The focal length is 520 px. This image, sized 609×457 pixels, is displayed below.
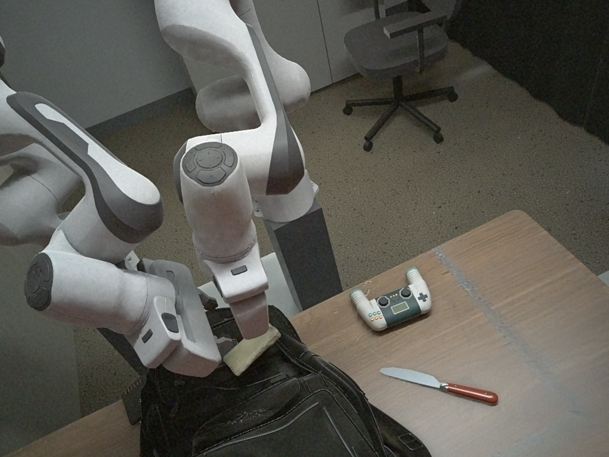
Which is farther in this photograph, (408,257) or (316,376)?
(408,257)

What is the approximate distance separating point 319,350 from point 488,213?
1528 millimetres

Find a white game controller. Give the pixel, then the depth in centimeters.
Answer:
(398, 301), 107.0 centimeters

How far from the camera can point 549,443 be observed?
873 mm

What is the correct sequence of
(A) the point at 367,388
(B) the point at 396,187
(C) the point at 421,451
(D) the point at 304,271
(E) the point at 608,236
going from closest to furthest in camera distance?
1. (C) the point at 421,451
2. (A) the point at 367,388
3. (D) the point at 304,271
4. (E) the point at 608,236
5. (B) the point at 396,187

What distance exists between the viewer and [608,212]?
221.3 centimetres

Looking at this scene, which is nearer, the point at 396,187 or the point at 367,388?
the point at 367,388

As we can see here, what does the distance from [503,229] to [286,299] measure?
2.736 ft

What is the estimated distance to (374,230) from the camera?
7.901 ft

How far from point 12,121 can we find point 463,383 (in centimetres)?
85.1

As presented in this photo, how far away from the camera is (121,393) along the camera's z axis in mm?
2101

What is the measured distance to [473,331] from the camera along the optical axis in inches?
40.77

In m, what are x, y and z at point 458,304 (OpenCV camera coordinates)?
(0.321, 0.157, 1.083)

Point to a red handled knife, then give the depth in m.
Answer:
(408, 373), 1.000 m

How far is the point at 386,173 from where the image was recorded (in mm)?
2649

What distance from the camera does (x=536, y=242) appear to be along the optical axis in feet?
3.764

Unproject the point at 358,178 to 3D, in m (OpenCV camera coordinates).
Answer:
(0.275, -0.257, 2.669)

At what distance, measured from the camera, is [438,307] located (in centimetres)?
108.8

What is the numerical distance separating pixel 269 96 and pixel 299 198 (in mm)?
592
